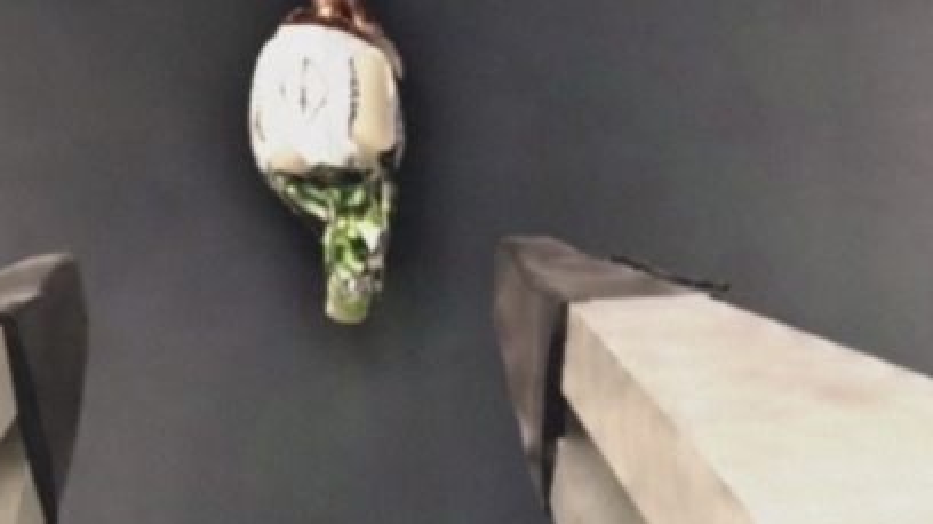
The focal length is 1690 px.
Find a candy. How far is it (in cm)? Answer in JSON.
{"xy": [344, 24], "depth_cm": 24.0}
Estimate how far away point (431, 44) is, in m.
0.253
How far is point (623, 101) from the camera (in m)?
0.248
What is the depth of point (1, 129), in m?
0.249
